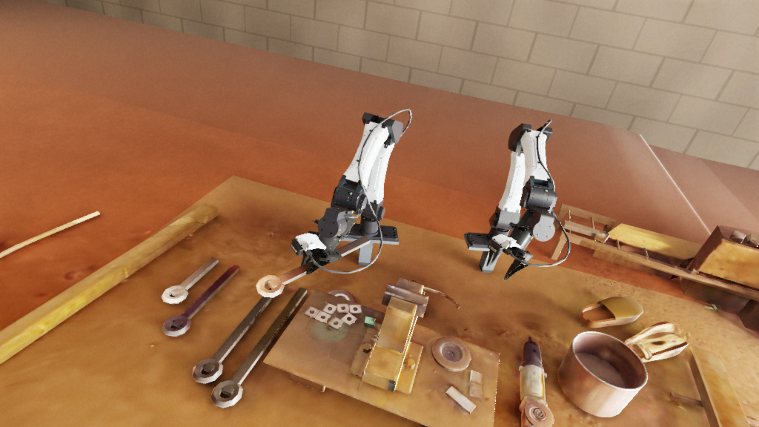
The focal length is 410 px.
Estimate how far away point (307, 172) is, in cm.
196.7
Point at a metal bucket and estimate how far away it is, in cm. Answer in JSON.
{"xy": [604, 368], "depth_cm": 115.6}
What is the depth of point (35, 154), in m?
1.766
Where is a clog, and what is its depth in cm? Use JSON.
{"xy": [614, 315], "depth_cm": 137.2}
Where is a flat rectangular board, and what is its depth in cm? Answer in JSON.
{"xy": [330, 358], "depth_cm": 97.9}
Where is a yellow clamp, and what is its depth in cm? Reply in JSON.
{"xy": [391, 353], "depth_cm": 95.7}
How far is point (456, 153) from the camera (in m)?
2.392
